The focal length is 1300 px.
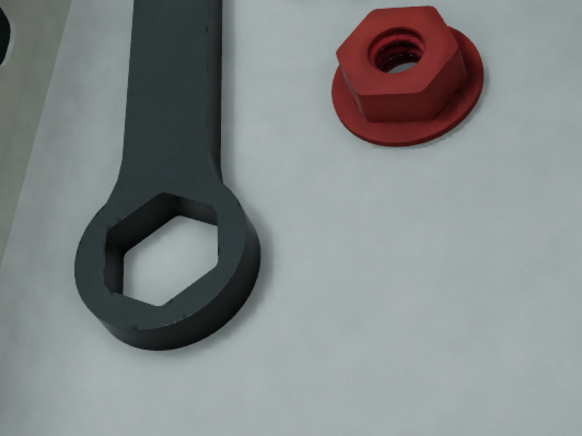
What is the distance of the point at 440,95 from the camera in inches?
10.69

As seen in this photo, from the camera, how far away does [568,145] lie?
0.866 ft

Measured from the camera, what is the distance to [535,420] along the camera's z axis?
23.4 centimetres

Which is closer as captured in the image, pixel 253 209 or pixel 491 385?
pixel 491 385

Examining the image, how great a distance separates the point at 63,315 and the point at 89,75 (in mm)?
66

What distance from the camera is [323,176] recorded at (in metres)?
0.277

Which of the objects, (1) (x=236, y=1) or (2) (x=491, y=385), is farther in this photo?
(1) (x=236, y=1)

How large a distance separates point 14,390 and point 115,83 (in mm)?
80

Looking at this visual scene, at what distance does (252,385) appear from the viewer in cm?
25.4

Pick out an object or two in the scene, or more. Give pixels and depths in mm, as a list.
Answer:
- toy spanner (181, 110): 285 mm
- red nut (397, 103): 270 mm

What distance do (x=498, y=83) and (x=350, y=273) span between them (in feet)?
0.176

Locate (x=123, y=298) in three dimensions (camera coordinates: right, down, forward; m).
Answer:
(-0.034, 0.016, 0.262)

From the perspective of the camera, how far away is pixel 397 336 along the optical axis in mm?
251

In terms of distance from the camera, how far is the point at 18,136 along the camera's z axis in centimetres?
29.7

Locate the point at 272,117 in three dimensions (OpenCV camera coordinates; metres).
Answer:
(-0.004, -0.022, 0.290)

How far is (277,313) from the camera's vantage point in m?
0.262

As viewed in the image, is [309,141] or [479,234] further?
[309,141]

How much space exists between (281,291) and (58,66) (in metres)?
0.089
